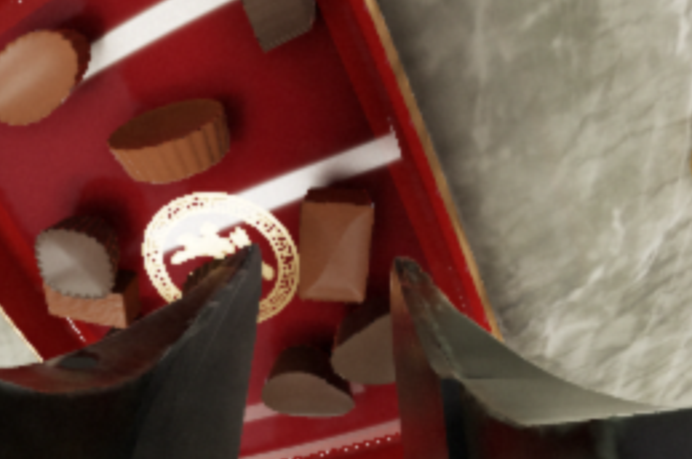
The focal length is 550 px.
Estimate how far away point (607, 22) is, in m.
0.155
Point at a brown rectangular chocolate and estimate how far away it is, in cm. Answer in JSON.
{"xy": [340, 265], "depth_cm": 17.3}
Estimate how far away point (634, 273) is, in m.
0.197
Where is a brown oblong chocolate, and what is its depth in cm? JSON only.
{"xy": [38, 70], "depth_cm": 13.8}
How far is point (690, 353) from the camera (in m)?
0.220
